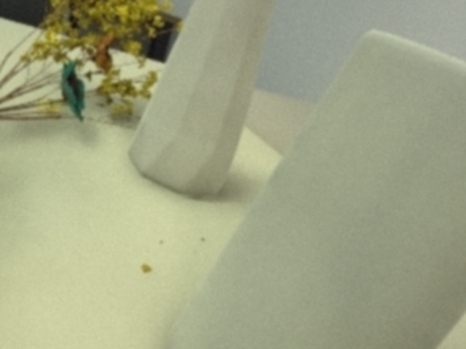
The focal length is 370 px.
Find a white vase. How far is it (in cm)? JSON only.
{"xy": [208, 122], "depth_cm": 23.1}
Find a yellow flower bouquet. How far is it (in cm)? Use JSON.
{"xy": [77, 94], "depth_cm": 25.8}
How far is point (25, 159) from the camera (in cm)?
21.9
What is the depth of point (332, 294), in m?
0.087
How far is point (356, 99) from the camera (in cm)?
8.1
